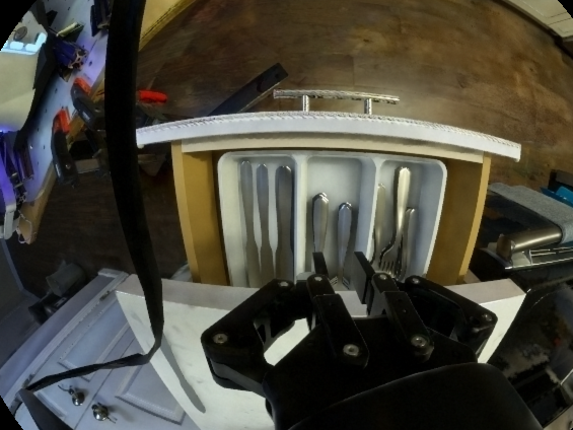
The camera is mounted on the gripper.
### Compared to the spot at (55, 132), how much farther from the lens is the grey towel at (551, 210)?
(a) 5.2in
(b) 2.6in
b

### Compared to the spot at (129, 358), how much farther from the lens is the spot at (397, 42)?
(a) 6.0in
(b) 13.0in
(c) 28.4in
c

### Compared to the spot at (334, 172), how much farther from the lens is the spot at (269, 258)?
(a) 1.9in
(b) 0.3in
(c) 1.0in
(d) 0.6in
a

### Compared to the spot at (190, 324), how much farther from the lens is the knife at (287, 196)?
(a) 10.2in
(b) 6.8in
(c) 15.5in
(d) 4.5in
d

